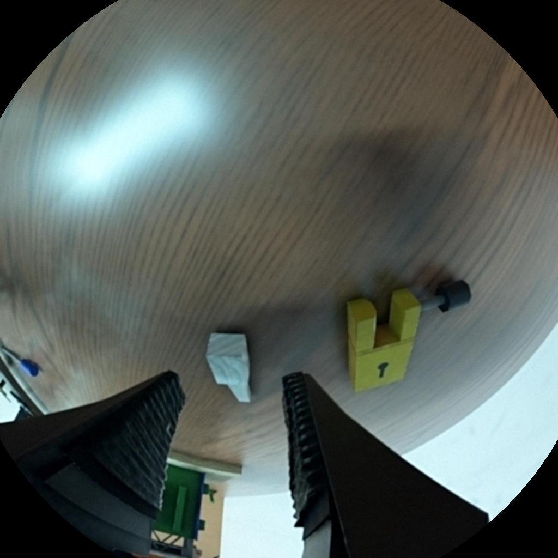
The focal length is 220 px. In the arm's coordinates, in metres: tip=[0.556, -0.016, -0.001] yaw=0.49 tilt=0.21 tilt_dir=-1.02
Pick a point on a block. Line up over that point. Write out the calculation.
Block: at (233, 371)
Going straight down, the gripper lands at: (234, 361)
Gap right in the picture: about -0.002 m
Gap up in the picture: about -0.009 m
Picture right, in the arm's axes = (cos(yaw), sin(yaw)) = (cos(0.49), sin(0.49)) = (0.882, 0.471)
Picture up, in the arm's axes = (-sin(yaw), cos(yaw)) = (-0.471, 0.882)
Move = gap right * picture right + gap up * picture up = -0.002 * (0.882, 0.471) + (-0.009) * (-0.471, 0.882) = (0.002, -0.009) m
Goal = tip + move = (0.556, -0.016) + (0.002, -0.009) = (0.558, -0.025) m
Distance to move = sqrt(0.002^2 + (-0.009)^2) = 0.009 m
Lined up before the move (within 0.02 m)? 0.009 < 0.02, so yes
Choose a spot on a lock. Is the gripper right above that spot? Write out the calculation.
Lock: at (373, 344)
Going straight down, the gripper lands at: (234, 361)
Gap right in the picture: about 0.062 m
Gap up in the picture: about 0.004 m
Picture right, in the arm's axes = (cos(yaw), sin(yaw)) = (cos(0.49), sin(0.49)) = (0.882, 0.471)
Picture up, in the arm's axes = (-sin(yaw), cos(yaw)) = (-0.471, 0.882)
Move = gap right * picture right + gap up * picture up = 0.062 * (0.882, 0.471) + 0.004 * (-0.471, 0.882) = (0.053, 0.033) m
Goal = tip + move = (0.556, -0.016) + (0.053, 0.033) = (0.609, 0.017) m
Distance to move = sqrt(0.053^2 + 0.033^2) = 0.062 m
Lined up (within 0.02 m)? 0.062 >= 0.02, so no
